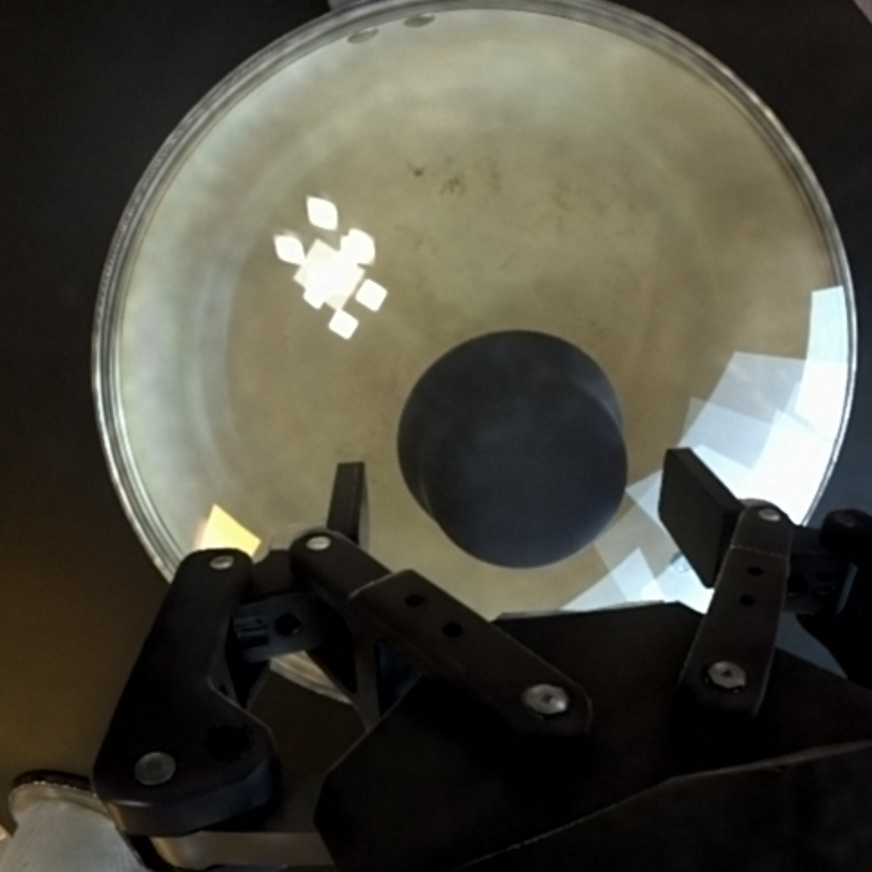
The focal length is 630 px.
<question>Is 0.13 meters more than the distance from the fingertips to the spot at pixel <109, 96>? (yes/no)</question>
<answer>No</answer>
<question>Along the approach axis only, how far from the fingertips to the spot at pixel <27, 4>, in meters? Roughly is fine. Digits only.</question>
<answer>0.10</answer>
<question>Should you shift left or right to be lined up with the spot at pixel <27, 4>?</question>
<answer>left</answer>
